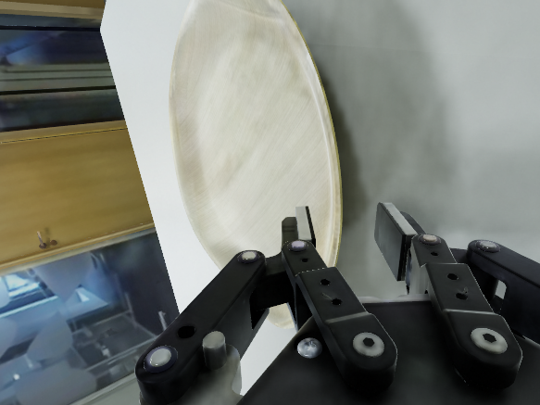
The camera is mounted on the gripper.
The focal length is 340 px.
For pixel (432,91) versus pixel (482,10), the deeper object is pixel (432,91).
From the lens, pixel (247,170) is about 0.294 m away.
Weighing pixel (358,332) against pixel (207,156) for camera distance, the nearer is pixel (358,332).
The distance between the camera and pixel (439,175) comes out to 0.154 m.
Along the camera's viewing axis, pixel (401,132) is 0.165 m out.
